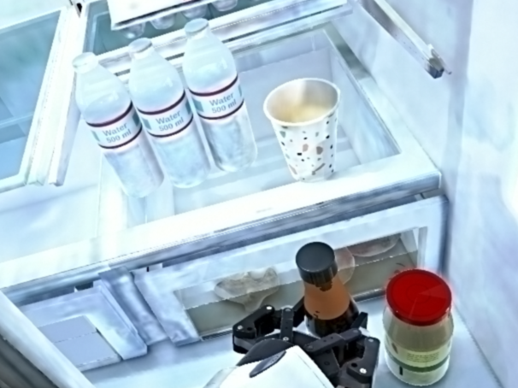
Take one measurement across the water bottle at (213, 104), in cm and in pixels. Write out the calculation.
Actual size ≈ 6.2 cm
Edge pixels: (195, 110), (243, 95)
Size in the image = √((243 - 195)² + (110 - 95)²) = 50 px
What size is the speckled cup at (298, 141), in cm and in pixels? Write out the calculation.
Actual size ≈ 12.4 cm
Edge pixels: (295, 178), (304, 77)
Size in the image = √((304 - 295)² + (178 - 77)²) = 101 px
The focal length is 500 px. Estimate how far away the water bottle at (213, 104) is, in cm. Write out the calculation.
Distance from the camera = focal length × actual size / size in the image = 500 × 6.2 / 50 = 62.0 cm
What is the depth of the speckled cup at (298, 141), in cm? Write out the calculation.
Distance from the camera = focal length × actual size / size in the image = 500 × 12.4 / 101 = 61.4 cm
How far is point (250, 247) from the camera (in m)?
0.617
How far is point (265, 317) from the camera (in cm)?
52.2
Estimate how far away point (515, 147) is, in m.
0.418
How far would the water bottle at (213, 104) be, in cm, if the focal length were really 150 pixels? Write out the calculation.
Distance from the camera = focal length × actual size / size in the image = 150 × 6.2 / 50 = 18.6 cm
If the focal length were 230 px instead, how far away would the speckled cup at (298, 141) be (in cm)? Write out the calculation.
Distance from the camera = focal length × actual size / size in the image = 230 × 12.4 / 101 = 28.2 cm
